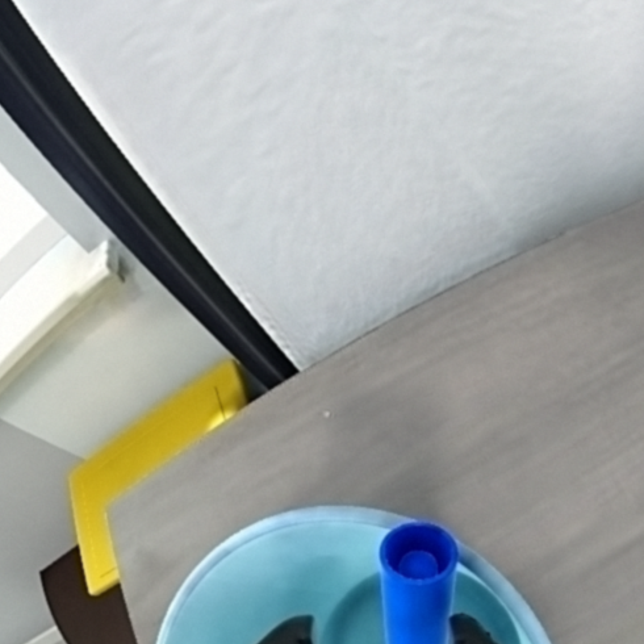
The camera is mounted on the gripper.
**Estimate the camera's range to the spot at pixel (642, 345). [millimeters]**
Roughly 191 millimeters from the viewpoint.

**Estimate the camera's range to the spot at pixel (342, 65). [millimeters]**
Roughly 163 millimeters from the viewpoint.

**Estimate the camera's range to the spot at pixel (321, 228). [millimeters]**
Roughly 218 millimeters from the viewpoint.

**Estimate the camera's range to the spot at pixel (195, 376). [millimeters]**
Roughly 597 millimeters from the viewpoint.

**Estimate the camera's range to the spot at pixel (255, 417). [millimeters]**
Roughly 248 millimeters from the viewpoint.

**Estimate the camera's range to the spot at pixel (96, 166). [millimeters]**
Roughly 286 millimeters from the viewpoint.

